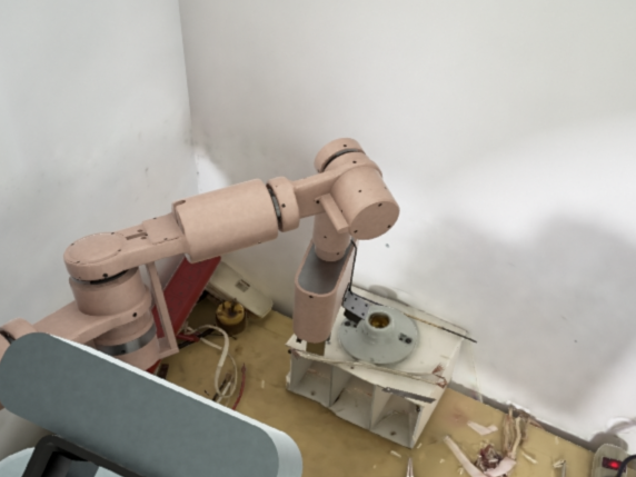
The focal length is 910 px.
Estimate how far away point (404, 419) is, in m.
1.35
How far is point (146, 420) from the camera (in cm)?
43.0
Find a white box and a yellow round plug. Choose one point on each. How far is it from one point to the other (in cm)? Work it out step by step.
White box: at (394, 417), depth ≈ 135.3 cm
Yellow round plug: at (231, 325), depth ≈ 142.6 cm
Offset in the image plane ≈ 28.9 cm
Depth offset = 142.6 − 135.3 = 7.3 cm
Total distance = √(offset in the image plane² + depth offset²) = √(28.9² + 7.3²) = 29.8 cm
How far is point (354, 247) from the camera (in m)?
1.12
